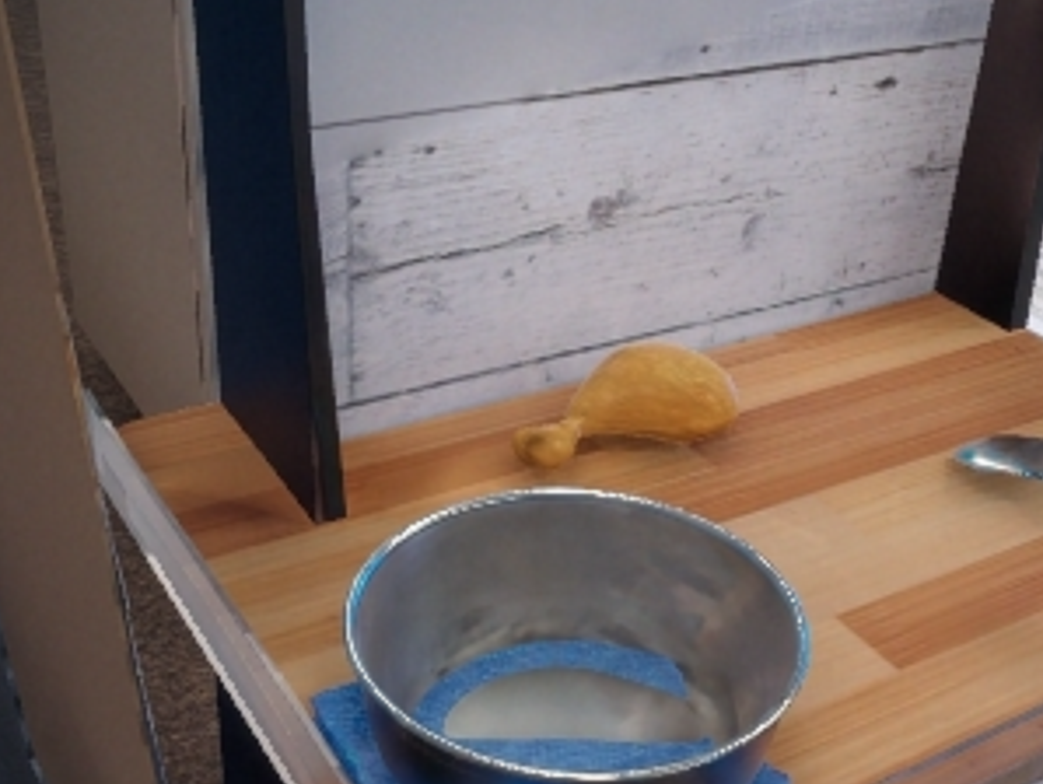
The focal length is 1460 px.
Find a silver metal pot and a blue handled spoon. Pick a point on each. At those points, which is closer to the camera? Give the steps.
Silver metal pot: pixel (726, 624), depth ≈ 40.6 cm
Blue handled spoon: pixel (1030, 460), depth ≈ 51.9 cm
Comparison: 40.6 < 51.9
Closer: silver metal pot
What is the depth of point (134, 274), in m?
1.37
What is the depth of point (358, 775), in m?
0.37
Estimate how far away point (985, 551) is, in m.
0.50
